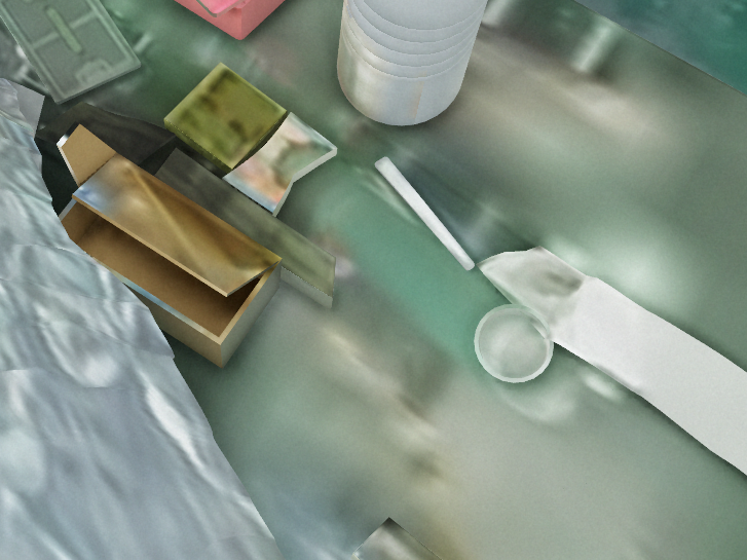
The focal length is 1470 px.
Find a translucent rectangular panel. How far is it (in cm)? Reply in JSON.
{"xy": [59, 54], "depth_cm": 90.6}
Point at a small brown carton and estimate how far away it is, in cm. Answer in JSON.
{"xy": [136, 230], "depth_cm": 80.0}
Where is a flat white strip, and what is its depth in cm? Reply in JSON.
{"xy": [705, 399], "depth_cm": 87.3}
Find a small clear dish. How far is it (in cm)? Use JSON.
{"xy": [514, 335], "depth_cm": 88.0}
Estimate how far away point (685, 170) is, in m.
0.935
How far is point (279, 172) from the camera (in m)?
0.884
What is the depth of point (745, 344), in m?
0.898
